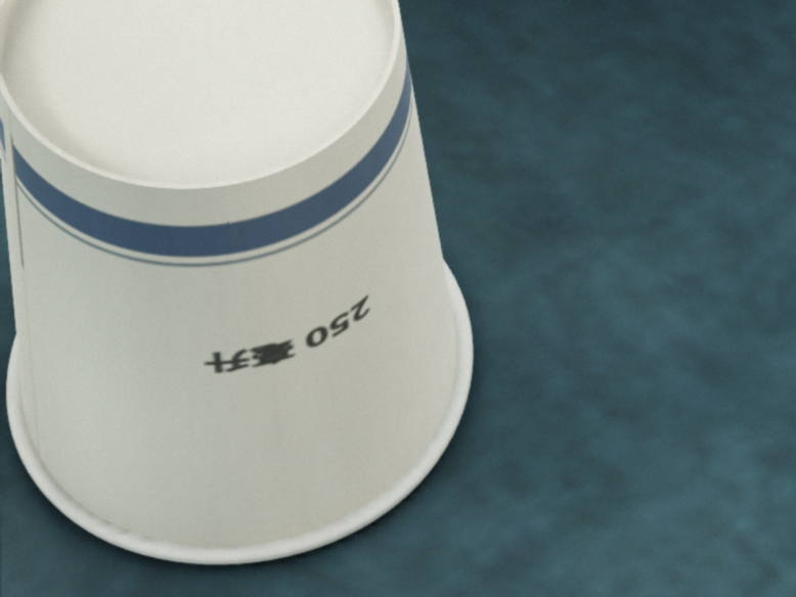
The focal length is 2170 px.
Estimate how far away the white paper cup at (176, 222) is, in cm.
30.4
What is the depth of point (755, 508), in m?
0.345
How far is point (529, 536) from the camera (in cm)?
34.1
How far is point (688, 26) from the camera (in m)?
0.404
